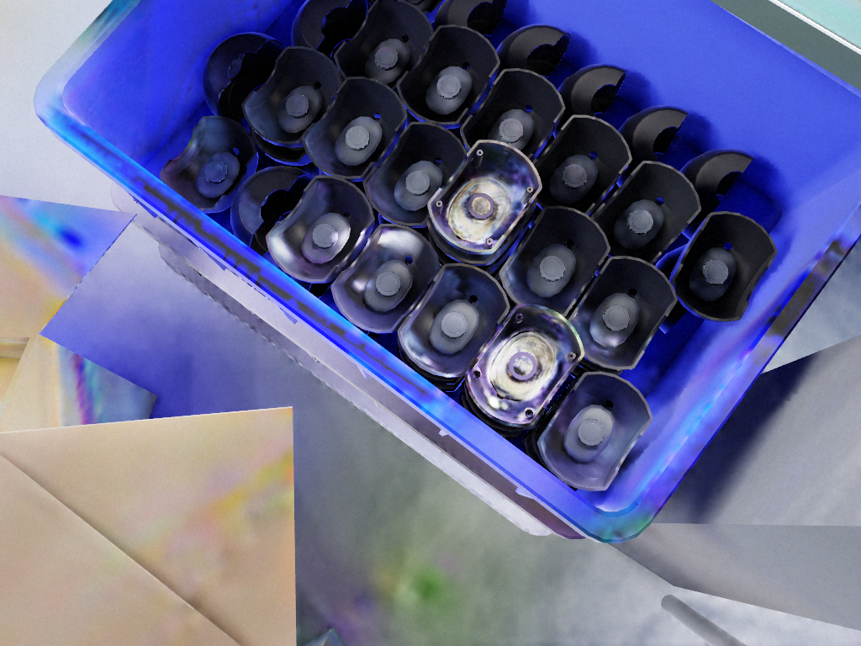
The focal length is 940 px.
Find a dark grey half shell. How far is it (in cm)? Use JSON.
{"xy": [569, 445], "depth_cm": 69.1}
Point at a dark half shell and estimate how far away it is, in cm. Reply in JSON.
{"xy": [466, 331], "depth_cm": 70.8}
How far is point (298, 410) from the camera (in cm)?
116.3
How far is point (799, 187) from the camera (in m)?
0.785
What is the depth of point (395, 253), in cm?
74.1
